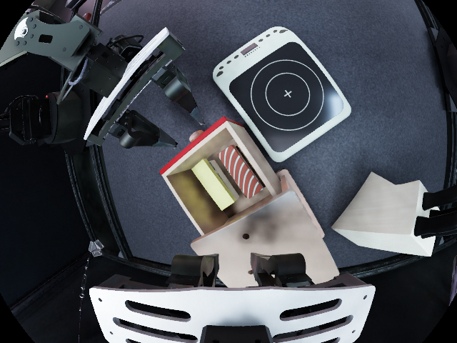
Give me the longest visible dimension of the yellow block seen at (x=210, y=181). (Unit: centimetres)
7.9
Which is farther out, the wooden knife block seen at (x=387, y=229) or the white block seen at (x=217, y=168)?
white block
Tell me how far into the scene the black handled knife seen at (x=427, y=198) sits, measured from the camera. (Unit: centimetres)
11.0
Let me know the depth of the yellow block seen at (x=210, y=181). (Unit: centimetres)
26.2
